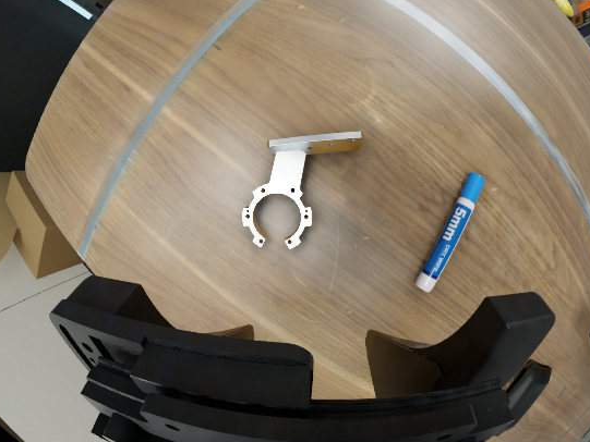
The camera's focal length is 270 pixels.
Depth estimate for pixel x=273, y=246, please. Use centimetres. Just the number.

23.8

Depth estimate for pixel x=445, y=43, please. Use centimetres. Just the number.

19.8

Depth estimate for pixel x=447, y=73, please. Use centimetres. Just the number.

20.3

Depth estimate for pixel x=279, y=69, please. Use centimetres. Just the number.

21.8

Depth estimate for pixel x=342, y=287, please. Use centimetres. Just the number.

23.7

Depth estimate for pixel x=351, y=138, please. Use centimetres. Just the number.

18.9

